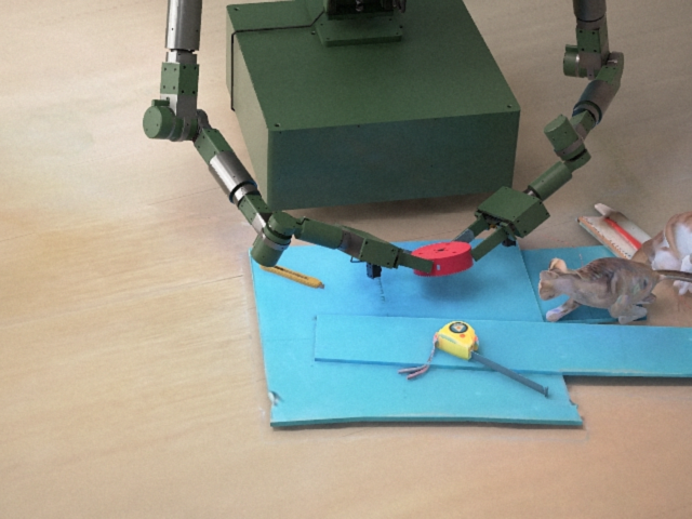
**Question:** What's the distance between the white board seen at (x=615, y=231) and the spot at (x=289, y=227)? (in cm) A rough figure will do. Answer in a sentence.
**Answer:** I get 75 centimetres.

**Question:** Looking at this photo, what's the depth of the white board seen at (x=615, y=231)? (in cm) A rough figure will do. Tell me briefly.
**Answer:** 393 centimetres from the camera.

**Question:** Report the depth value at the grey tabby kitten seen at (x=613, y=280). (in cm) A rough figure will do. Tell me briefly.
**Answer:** Depth: 365 centimetres.

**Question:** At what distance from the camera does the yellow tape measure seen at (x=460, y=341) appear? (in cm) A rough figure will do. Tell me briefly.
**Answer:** About 355 centimetres from the camera.

